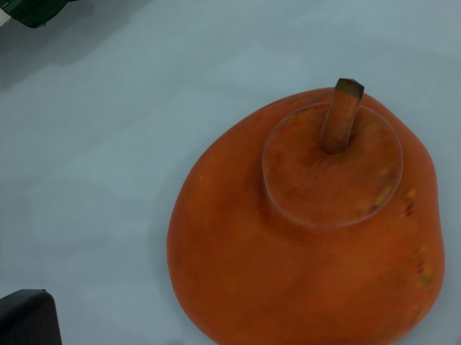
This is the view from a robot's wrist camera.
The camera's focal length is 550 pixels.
(1) need to line up on the surface at [359, 201], how much each way
Solution: Move the gripper 1.5 centimetres to the right and 1.5 centimetres up.
(2) The orange near [254, 248] is on the left or the right of the end effector?
Solution: The answer is left.
(3) Along the gripper's pointing direction, how far is the fingertip plane from the surface at [236, 323]?
Solution: About 4.0 centimetres along the axis.
(4) How far does the hand need to go straight ahead to be even with the surface at [359, 201]?
Solution: Something like 3.0 centimetres.
(5) am i left of the surface at [370, 287]
Solution: yes
